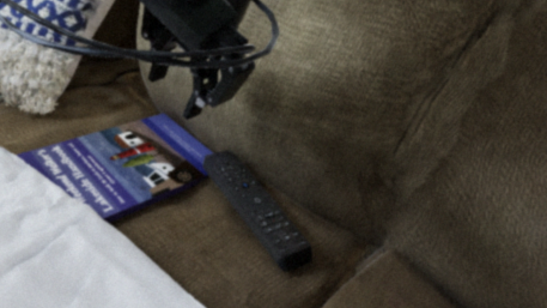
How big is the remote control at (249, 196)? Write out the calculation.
Real span ≈ 18.1 cm
Edge pixels: (215, 152), (302, 265)
Span in the image = √((302 − 215)² + (265 − 152)²) = 143 px
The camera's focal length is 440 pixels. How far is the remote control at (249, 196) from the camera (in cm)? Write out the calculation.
Distance = focal length × real span ÷ span in the image = 440 × 18.1 ÷ 143 = 55.7 cm
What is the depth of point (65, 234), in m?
0.45
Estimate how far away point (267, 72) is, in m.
0.53
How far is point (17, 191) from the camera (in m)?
0.49
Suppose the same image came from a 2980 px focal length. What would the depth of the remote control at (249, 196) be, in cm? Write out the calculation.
Distance = focal length × real span ÷ span in the image = 2980 × 18.1 ÷ 143 = 377.2 cm
